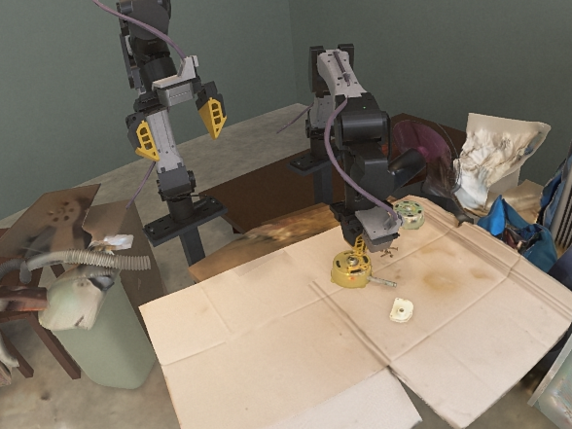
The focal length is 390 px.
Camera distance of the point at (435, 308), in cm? 64.9 centimetres
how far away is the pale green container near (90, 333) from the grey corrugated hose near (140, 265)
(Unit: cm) 23.7 centimetres
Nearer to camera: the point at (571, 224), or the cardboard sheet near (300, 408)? The cardboard sheet near (300, 408)
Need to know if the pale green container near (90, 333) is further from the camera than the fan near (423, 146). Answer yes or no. No
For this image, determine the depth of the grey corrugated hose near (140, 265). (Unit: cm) 96.2 centimetres
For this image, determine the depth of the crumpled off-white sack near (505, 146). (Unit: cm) 117.9 centimetres
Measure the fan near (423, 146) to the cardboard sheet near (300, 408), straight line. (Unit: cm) 108.8 centimetres
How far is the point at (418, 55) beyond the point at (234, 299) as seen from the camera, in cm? 134.0 centimetres
